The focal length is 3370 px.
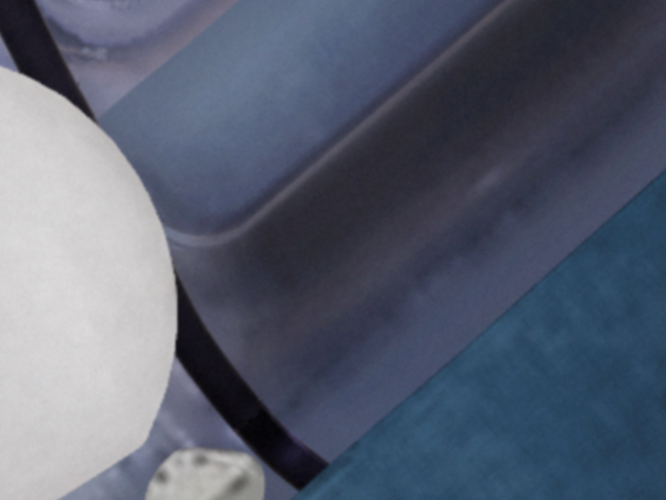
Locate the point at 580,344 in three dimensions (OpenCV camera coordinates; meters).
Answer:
(0.081, 0.031, 1.112)

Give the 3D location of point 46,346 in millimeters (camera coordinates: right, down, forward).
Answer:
(-62, 21, 723)

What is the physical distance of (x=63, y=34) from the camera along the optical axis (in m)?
1.236

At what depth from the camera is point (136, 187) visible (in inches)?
29.88

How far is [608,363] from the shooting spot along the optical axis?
111.3 cm

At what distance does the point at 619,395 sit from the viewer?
1112 mm

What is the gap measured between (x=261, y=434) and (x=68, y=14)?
0.205 meters

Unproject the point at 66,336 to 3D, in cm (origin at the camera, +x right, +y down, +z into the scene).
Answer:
(-5.7, 1.9, 72.6)

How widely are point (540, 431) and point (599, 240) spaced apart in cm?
6.6

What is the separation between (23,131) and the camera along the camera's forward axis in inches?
28.98

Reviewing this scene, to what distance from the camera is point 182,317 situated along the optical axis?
4.137 ft

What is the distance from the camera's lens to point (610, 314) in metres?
1.113

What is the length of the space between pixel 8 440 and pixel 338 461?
0.388 meters

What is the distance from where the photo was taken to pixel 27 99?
0.748 metres

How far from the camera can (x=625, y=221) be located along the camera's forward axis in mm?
1114
